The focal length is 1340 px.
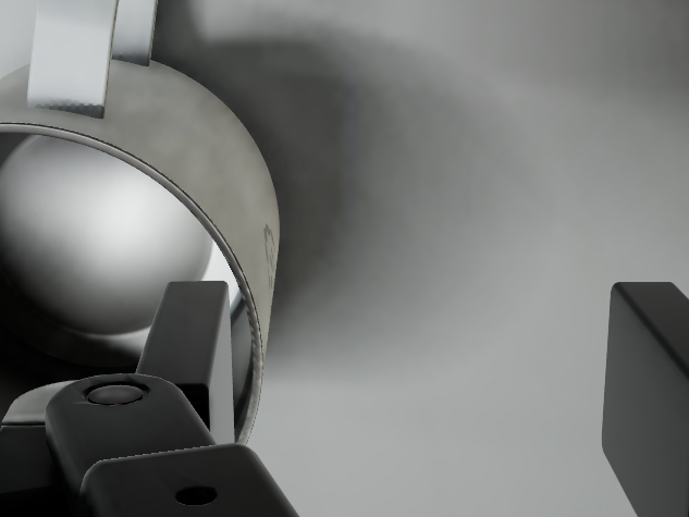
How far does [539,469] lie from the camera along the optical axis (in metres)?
0.344

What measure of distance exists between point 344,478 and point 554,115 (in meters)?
0.106

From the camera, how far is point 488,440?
0.342 metres

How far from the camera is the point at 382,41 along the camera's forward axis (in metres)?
0.313

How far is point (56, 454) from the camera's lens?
0.105 meters

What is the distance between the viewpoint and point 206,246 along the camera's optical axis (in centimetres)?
31.8

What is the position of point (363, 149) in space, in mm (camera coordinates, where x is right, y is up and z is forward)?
(4, 26, 320)

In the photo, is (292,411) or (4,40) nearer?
(4,40)

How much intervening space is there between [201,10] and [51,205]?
57 mm

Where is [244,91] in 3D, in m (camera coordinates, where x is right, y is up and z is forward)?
(-0.024, 0.039, 0.316)

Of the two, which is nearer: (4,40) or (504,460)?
(4,40)

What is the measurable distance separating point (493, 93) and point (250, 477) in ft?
0.789

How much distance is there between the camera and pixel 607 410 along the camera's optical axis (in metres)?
0.158

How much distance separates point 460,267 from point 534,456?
0.179 feet

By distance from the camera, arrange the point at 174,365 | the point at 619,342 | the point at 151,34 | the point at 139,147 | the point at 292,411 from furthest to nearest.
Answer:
the point at 292,411 > the point at 151,34 > the point at 139,147 > the point at 619,342 > the point at 174,365

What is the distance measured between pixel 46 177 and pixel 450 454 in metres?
0.123

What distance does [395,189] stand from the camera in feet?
1.060

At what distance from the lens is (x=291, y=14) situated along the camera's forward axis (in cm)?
31.1

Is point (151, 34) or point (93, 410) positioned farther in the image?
point (151, 34)

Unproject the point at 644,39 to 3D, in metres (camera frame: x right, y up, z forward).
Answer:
(0.070, 0.051, 0.314)

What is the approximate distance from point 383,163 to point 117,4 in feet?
0.342

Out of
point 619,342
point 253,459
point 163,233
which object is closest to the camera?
point 253,459

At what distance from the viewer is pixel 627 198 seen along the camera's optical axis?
0.325m
